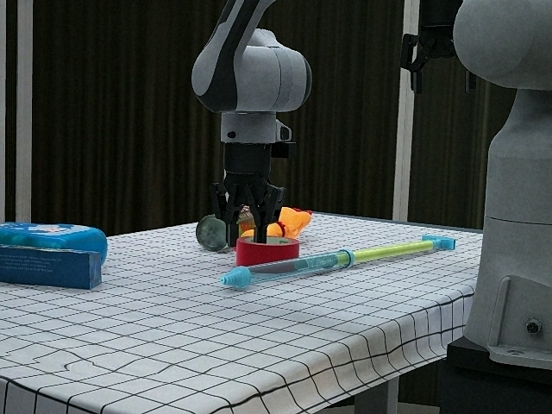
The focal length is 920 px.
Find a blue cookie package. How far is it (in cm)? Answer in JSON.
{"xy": [65, 276], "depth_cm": 126.2}
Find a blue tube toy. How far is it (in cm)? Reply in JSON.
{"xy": [254, 276], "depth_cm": 131.5}
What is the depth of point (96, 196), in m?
2.24
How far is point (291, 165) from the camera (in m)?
2.32
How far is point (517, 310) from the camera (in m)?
0.95
